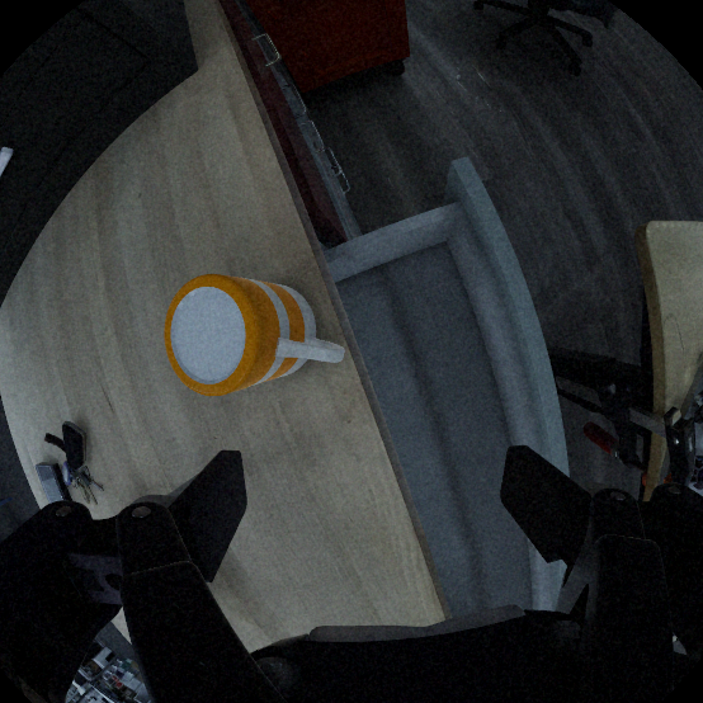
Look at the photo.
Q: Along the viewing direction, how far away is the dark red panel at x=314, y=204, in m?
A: Close to 0.258 m.
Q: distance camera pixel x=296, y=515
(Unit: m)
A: The depth is 0.246 m.
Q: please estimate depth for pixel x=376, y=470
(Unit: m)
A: I'd say 0.228 m.
